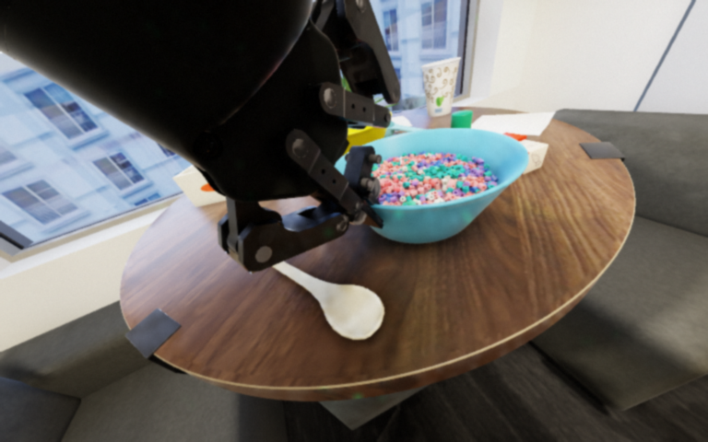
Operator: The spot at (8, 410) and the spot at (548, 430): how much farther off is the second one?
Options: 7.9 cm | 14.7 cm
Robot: 14.7 cm
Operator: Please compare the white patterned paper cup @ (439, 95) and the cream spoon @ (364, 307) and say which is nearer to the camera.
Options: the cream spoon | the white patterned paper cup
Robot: the cream spoon
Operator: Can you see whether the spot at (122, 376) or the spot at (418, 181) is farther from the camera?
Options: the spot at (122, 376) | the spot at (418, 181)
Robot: the spot at (122, 376)
